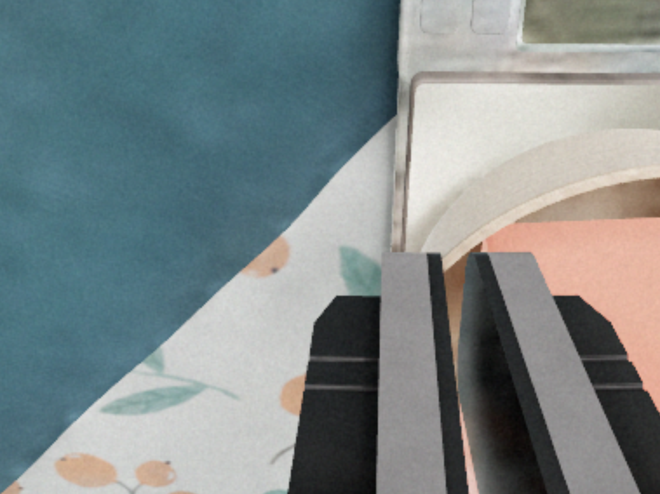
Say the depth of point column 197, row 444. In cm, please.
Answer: 31.7
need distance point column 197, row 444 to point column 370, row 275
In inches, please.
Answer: 5.1
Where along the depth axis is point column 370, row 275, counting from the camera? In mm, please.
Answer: 250
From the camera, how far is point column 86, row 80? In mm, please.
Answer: 211
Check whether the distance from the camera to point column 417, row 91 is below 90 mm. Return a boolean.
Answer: False
